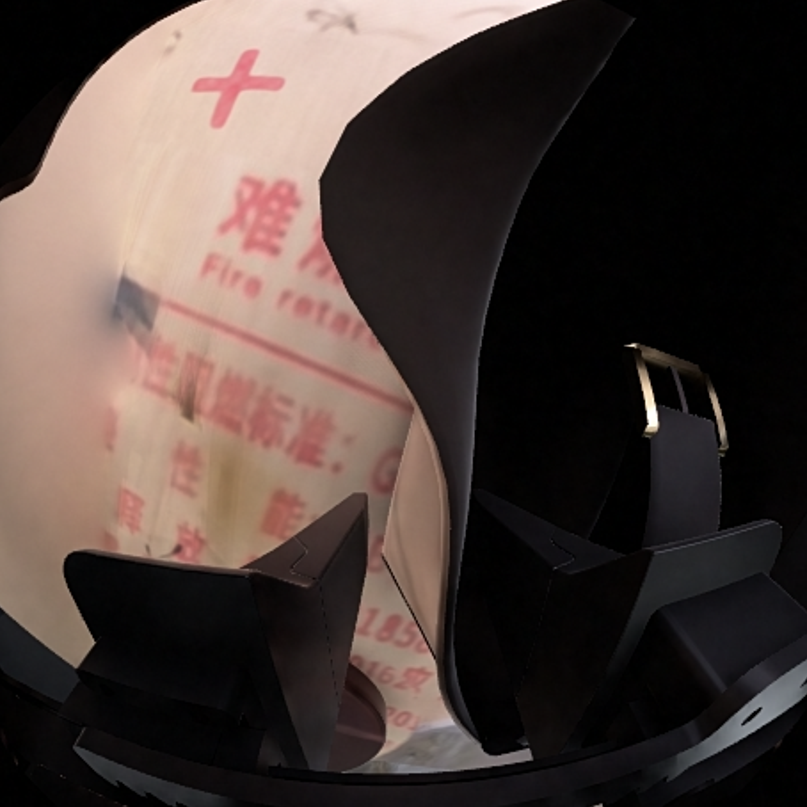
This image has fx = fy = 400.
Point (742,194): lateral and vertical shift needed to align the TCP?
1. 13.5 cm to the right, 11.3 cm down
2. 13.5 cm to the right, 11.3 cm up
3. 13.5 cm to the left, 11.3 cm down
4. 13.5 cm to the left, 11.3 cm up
2.
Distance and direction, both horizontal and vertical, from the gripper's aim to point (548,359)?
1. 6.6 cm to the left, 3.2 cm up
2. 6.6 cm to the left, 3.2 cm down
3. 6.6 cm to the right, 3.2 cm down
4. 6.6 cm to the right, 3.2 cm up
4.
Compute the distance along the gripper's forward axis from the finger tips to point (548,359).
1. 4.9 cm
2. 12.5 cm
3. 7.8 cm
3.
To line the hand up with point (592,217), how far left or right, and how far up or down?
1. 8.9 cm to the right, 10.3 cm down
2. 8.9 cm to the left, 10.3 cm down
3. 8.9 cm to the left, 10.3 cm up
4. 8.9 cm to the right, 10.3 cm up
4.
